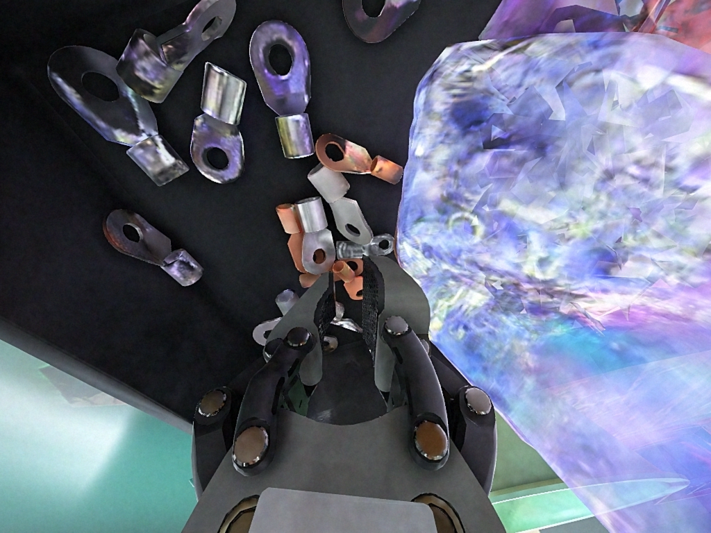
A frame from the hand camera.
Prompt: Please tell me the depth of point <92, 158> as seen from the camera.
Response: 10.1 centimetres.

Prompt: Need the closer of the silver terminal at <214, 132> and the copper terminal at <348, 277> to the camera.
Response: The silver terminal.

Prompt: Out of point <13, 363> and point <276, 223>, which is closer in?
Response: Point <276, 223>.

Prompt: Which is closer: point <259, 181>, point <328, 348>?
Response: Point <259, 181>.

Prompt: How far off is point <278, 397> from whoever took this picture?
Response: 6.6 centimetres.

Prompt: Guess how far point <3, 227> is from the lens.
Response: 7.5 centimetres.

